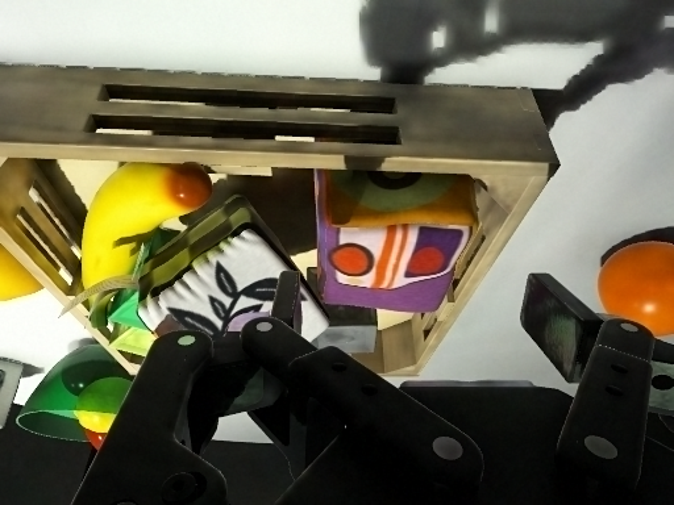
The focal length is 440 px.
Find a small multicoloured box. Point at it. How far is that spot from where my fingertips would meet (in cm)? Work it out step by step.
Where the fingertips would meet: at (406, 280), depth ~ 17.3 cm
Small multicoloured box: at (378, 240), depth ~ 19.5 cm
Ahead = object depth - fingertip depth = 19.5 - 17.3 = 2.2 cm
Right of the fingertips ~ -0.9 cm
Down from the fingertips ~ -1.6 cm
Straight-line distance = sqrt(ahead**2 + right**2 + down**2) = sqrt(2.2**2 + (-0.9)**2 + (-1.6)**2) = 2.9 cm
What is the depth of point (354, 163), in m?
0.197
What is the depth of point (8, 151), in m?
0.189
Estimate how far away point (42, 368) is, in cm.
56.6
